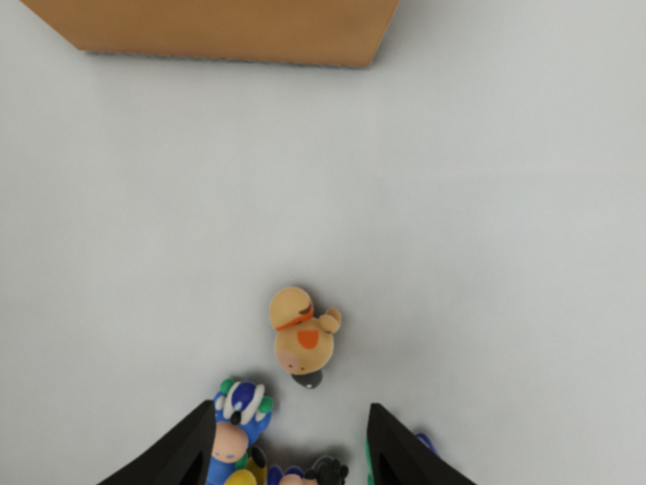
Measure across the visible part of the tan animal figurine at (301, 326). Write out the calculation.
True size ≈ 4.0 cm
Edges: (286, 370), (311, 300)
Apparent size = √((311 − 286)² + (370 − 300)²) = 74 px
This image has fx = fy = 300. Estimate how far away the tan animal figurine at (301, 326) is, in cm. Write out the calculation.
Depth = focal length × true size / apparent size = 300 × 4.0 / 74 = 16.2 cm
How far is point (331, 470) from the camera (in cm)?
18.0
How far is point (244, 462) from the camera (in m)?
0.174
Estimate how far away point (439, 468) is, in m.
0.066
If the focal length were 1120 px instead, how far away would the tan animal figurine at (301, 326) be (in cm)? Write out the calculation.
Depth = focal length × true size / apparent size = 1120 × 4.0 / 74 = 60.5 cm
